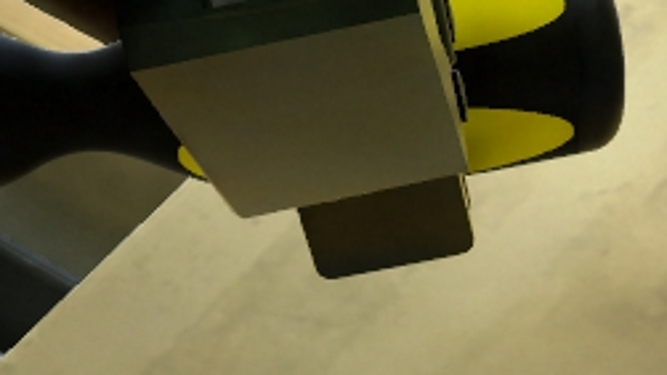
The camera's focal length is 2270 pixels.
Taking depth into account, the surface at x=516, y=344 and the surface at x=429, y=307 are 16 mm apart.
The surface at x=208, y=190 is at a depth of 399 mm.
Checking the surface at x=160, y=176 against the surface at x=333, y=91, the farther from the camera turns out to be the surface at x=160, y=176.
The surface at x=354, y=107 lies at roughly 219 mm from the camera.
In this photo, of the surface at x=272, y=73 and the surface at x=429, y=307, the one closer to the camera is the surface at x=272, y=73.
